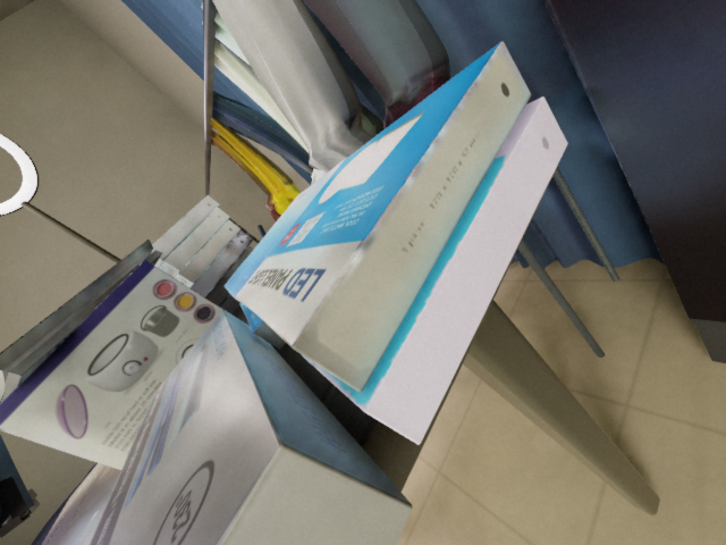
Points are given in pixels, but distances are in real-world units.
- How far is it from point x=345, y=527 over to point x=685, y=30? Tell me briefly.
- Looks like 16.8 in.
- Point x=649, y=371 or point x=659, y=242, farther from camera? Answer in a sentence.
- Point x=649, y=371 is deeper.
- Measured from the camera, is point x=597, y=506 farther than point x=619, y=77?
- yep
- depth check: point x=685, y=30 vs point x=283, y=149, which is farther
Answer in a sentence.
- Point x=283, y=149 is further.
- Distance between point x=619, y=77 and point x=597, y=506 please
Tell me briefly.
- Around 28.0 in.
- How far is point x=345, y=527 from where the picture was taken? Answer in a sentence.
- I'd estimate 3.1 in.
